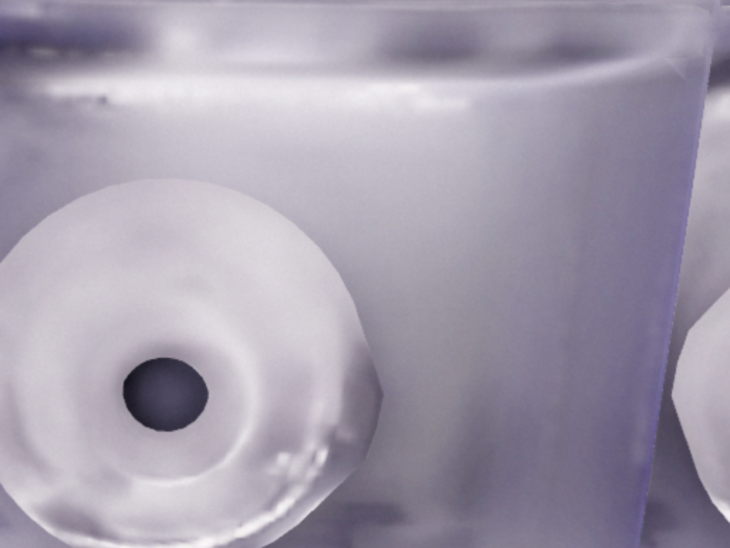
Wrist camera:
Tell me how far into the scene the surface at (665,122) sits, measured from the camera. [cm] 8.9
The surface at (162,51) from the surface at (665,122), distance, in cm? 4.2
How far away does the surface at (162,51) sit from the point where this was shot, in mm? 82
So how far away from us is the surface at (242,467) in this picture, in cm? 9.3
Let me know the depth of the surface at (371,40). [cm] 8.4
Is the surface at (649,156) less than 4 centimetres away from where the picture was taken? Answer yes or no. no
